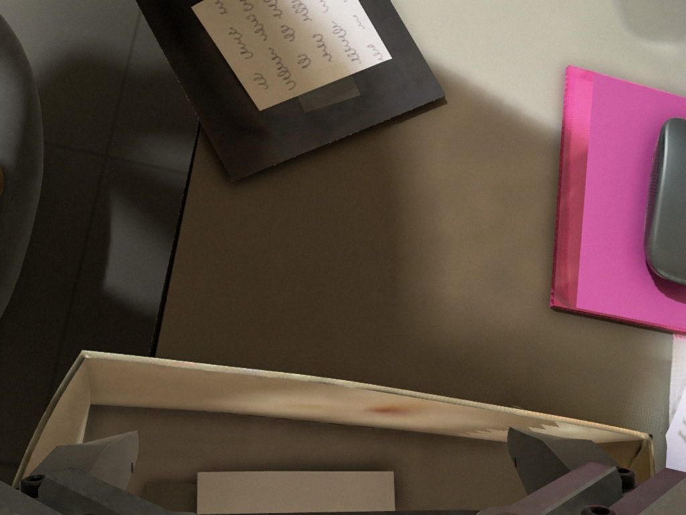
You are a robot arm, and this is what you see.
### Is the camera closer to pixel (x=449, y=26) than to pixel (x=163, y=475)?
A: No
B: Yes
A

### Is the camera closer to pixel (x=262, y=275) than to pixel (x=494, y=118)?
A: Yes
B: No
A

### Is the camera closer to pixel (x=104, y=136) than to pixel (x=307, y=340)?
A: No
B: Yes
A

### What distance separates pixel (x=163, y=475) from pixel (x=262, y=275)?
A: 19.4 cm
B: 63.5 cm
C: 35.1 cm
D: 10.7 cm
D

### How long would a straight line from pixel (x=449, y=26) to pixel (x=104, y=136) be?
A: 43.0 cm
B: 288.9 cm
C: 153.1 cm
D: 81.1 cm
D

